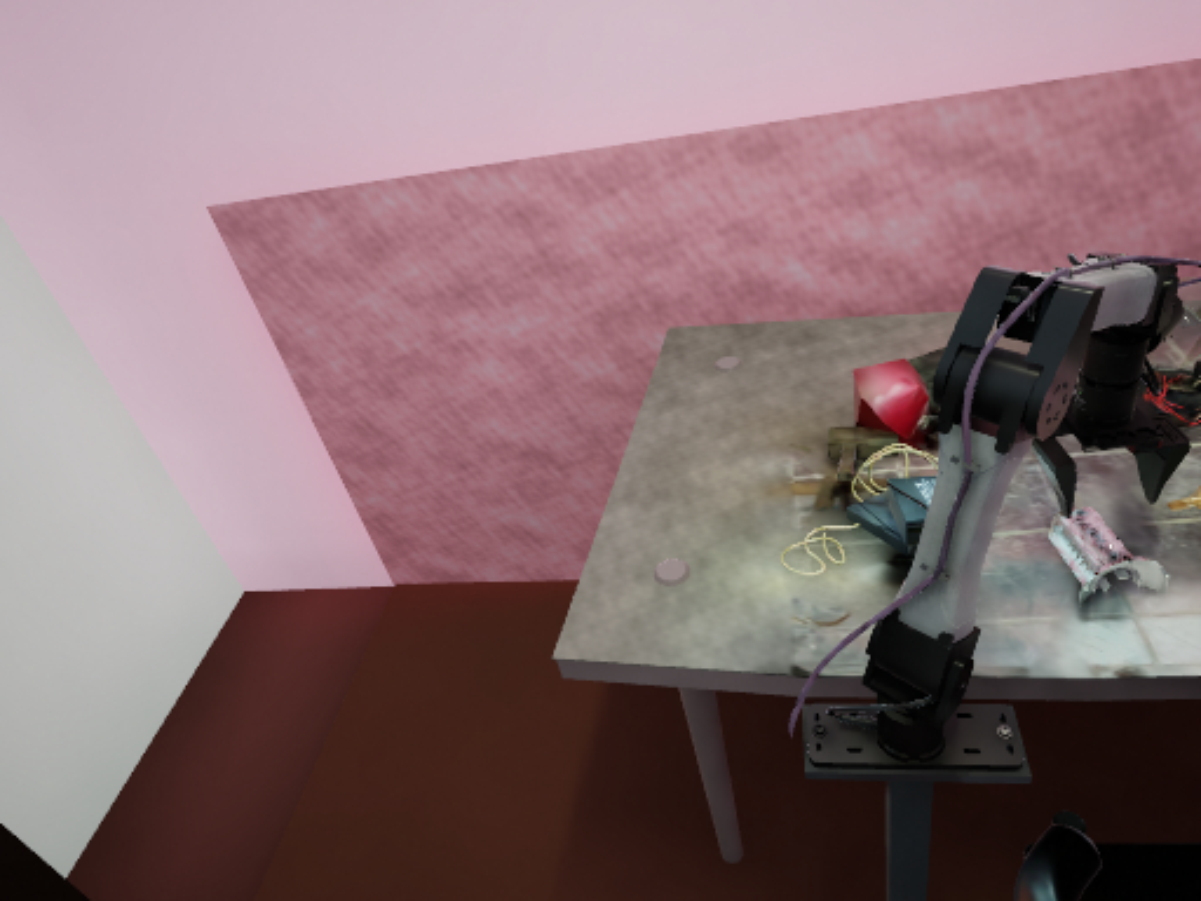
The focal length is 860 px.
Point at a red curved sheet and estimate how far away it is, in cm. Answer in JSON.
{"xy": [906, 411], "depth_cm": 119.5}
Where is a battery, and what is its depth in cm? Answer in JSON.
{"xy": [878, 512], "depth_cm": 112.5}
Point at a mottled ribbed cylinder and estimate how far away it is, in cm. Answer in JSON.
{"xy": [1075, 531], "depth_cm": 101.1}
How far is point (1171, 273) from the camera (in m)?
0.825
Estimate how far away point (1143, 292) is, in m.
0.791
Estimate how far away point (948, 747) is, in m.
0.844
